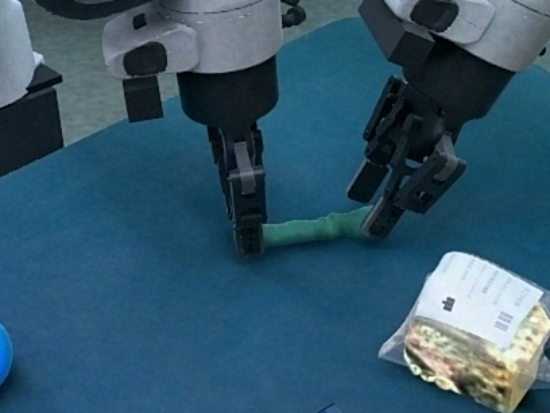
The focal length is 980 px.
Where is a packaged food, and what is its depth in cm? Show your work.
Position in the image: (500, 351)
Edges: (467, 396), (521, 276)
Span in pixels = sqrt((521 - 467)**2 + (396 - 276)**2) = 132 px
True span ~ 9.0 cm
Depth = focal length * true span / span in pixels = 980 * 9.0 / 132 = 66.8 cm
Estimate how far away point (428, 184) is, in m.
0.731
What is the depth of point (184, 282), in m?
0.785
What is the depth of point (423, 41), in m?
0.684
